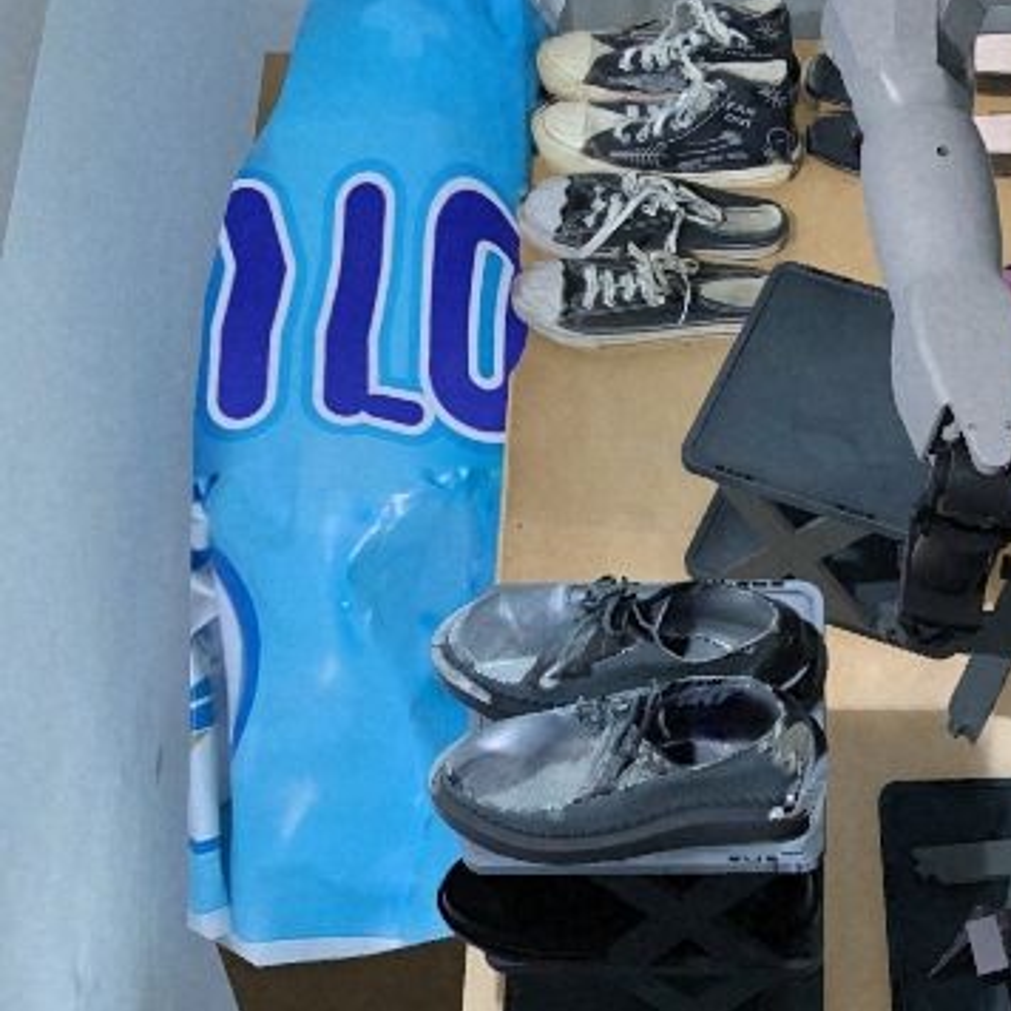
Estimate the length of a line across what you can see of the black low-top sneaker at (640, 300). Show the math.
Physical span ≈ 10.0 cm
Opposite edges: (635, 244), (646, 349)
Span in the image = √((646 − 635)² + (349 − 244)²) = 106 px
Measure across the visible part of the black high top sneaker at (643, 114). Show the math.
Physical span ≈ 27.6 cm
Opposite edges: (531, 106), (800, 127)
Span in the image = √((800 − 531)² + (127 − 106)²) = 270 px
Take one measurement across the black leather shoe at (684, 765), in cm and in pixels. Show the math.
Physical span ≈ 29.3 cm
Opposite edges: (429, 792), (829, 750)
Span in the image = √((829 − 429)² + (792 − 750)²) = 402 px
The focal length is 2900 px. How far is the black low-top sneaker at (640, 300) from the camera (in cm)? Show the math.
Depth = focal length × physical span ÷ span in the image = 2900 × 10.0 ÷ 106 = 273.6 cm
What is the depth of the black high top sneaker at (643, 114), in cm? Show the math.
Depth = focal length × physical span ÷ span in the image = 2900 × 27.6 ÷ 270 = 296.4 cm
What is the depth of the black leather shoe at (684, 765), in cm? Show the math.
Depth = focal length × physical span ÷ span in the image = 2900 × 29.3 ÷ 402 = 211.4 cm
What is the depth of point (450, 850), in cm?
268.0
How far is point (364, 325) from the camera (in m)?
2.785
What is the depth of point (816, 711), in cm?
216.7
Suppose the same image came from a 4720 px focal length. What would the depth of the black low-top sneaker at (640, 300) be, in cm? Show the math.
Depth = focal length × physical span ÷ span in the image = 4720 × 10.0 ÷ 106 = 445.3 cm
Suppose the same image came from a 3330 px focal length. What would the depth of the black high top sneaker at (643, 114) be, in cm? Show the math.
Depth = focal length × physical span ÷ span in the image = 3330 × 27.6 ÷ 270 = 340.4 cm
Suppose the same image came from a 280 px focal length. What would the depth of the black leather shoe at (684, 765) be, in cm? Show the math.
Depth = focal length × physical span ÷ span in the image = 280 × 29.3 ÷ 402 = 20.4 cm
